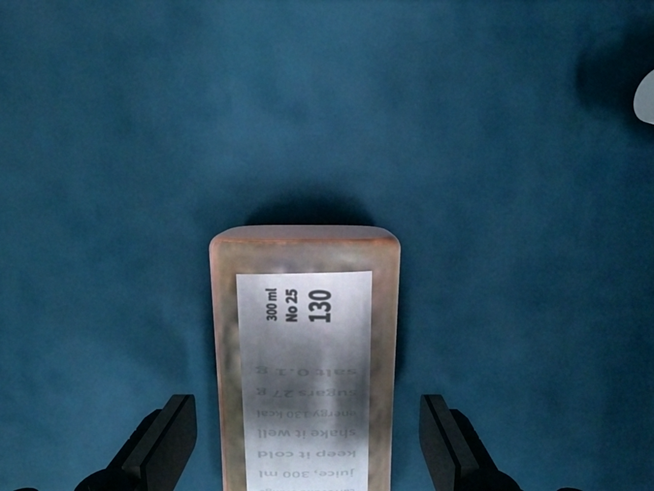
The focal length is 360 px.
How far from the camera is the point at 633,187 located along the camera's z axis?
0.146 meters

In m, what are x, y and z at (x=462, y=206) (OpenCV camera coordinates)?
(0.055, -0.016, 0.147)

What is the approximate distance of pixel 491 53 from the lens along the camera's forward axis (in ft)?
0.447

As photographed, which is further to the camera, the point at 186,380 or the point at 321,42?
the point at 186,380

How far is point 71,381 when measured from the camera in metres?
0.160

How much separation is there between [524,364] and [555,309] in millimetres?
28

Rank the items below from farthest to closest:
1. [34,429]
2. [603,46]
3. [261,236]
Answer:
[34,429] > [603,46] > [261,236]

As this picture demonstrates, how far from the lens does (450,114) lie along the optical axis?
14.0 centimetres

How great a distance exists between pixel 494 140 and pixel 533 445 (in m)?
0.138

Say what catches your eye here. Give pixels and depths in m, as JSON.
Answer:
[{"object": "brown bottle", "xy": [316, 306], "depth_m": 0.111}]

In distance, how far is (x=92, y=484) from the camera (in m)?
0.091

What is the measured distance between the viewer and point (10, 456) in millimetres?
166

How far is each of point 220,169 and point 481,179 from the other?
0.104 m

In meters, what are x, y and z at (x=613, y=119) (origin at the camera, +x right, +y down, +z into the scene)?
(0.111, -0.049, 0.141)

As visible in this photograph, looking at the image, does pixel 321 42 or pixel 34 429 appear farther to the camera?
pixel 34 429

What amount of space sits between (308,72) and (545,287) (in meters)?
0.130

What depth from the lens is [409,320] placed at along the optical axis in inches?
6.11

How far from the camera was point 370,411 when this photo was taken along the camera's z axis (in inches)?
4.70
